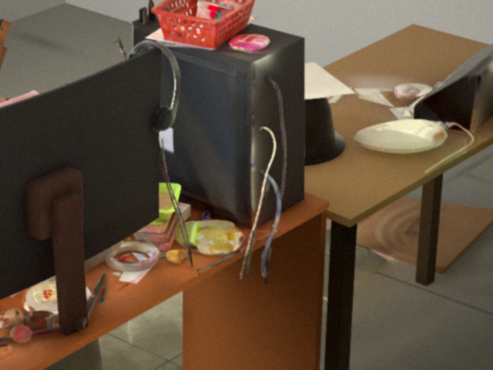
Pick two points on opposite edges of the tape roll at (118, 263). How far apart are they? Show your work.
True size ≈ 10.0 cm
Edges: (106, 256), (158, 256)
Size in pixels = 158 - 106 = 52 px
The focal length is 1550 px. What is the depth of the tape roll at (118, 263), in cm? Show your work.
Depth = focal length · true size / size in pixels = 1550 · 10.0 / 52 = 298.1 cm
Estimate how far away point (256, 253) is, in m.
3.373
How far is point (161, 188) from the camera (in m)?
3.088
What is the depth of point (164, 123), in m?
2.844
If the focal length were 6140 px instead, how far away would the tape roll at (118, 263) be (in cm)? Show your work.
Depth = focal length · true size / size in pixels = 6140 · 10.0 / 52 = 1180.8 cm
